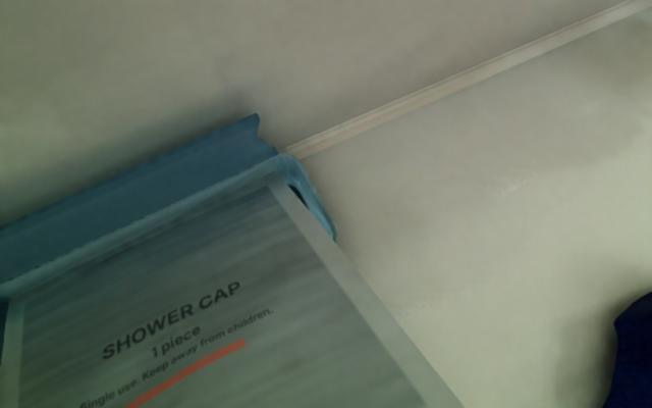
Please report the distance between the lens and point [485, 174]. Give it in centimetres.
=> 20.8 centimeters
Seen from the camera, which is farther off, point [574, 108] or point [295, 13]?
=> point [574, 108]
Point [574, 108] to point [55, 98], how far in centimetres?
=> 21.1 centimeters
From the camera, how far is point [305, 85] in centimetres?
=> 16.1 centimeters
